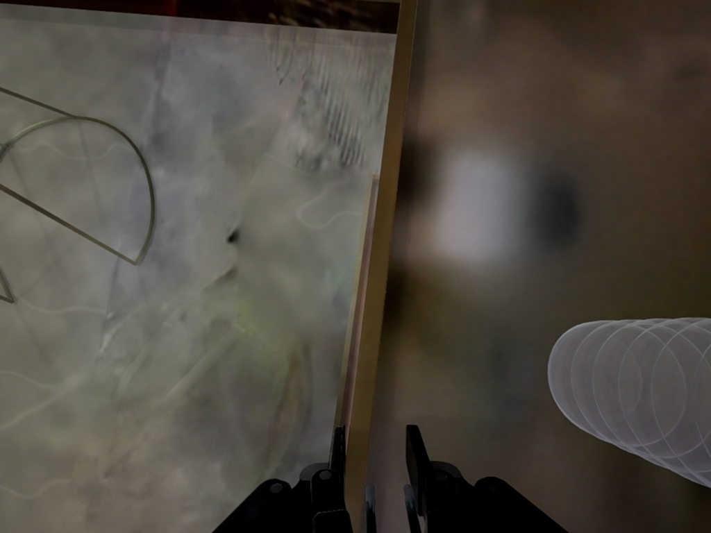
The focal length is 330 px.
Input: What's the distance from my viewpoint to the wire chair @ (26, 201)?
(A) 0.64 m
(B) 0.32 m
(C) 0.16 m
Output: (A)
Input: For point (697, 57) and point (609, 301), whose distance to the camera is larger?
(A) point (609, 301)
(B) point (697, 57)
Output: (B)
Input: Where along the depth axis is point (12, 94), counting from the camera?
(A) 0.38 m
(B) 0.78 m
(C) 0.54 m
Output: (B)
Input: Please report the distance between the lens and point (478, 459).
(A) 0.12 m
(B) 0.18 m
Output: (B)
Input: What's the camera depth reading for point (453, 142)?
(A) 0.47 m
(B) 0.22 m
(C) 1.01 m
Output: (B)
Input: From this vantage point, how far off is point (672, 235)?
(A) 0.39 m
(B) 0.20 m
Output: (B)
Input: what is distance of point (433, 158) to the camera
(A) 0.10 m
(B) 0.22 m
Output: (B)
